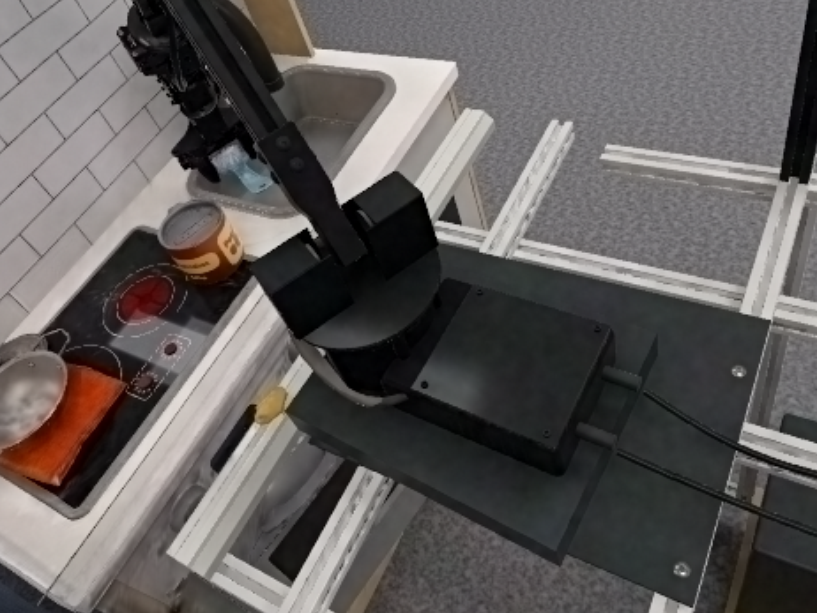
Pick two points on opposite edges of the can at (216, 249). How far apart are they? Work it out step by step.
Real size ≈ 6.3 cm
Opposite edges: (182, 270), (238, 236)
Apparent size = √((238 − 182)² + (270 − 236)²) = 66 px
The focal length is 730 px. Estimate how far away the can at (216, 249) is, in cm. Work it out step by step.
Depth = focal length × real size ÷ apparent size = 730 × 6.3 ÷ 66 = 69.7 cm
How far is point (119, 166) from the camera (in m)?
0.82
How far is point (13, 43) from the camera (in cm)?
69.3
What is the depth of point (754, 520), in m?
0.97
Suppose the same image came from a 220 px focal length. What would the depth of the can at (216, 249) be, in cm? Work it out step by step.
Depth = focal length × real size ÷ apparent size = 220 × 6.3 ÷ 66 = 21.0 cm
